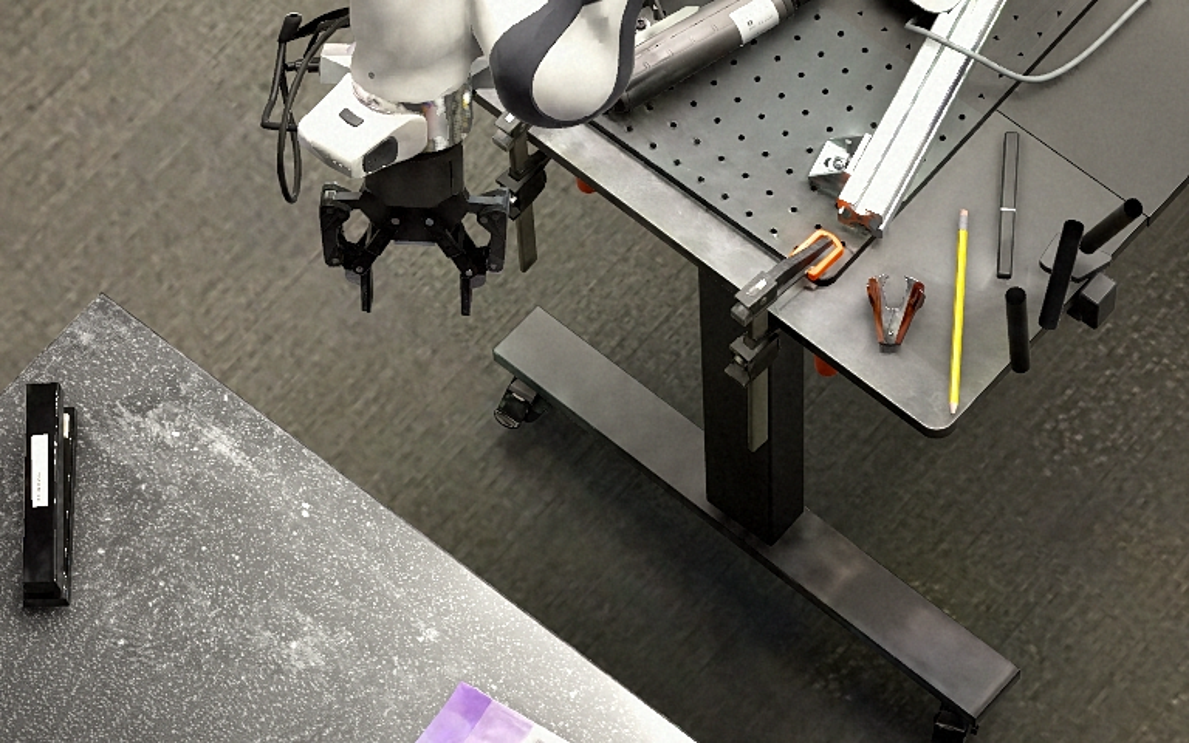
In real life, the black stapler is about 17 centimeters long.
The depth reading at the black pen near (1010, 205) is 384 centimeters.
